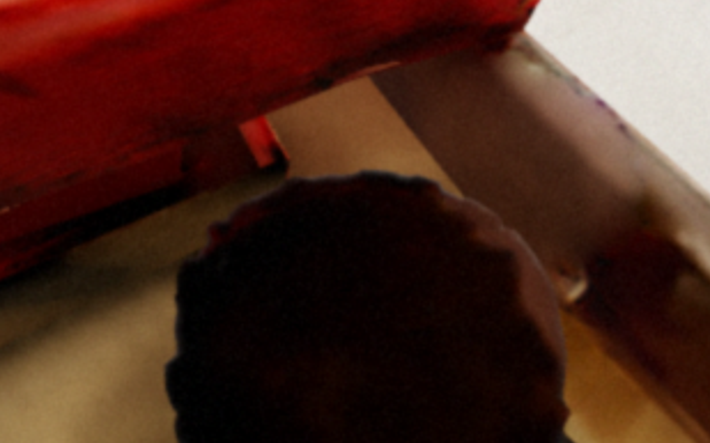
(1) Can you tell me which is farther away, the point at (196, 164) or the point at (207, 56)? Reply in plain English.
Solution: the point at (196, 164)
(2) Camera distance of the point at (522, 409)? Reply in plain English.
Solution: I'd say 6.4cm.
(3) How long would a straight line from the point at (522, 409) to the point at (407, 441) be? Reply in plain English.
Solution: I get 1.8cm.
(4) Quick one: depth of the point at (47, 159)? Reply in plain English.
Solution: Its depth is about 6.6cm.
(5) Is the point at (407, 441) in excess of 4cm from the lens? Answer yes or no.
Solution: Yes
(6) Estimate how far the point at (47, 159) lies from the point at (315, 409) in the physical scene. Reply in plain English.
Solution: About 5.4cm, straight-line.
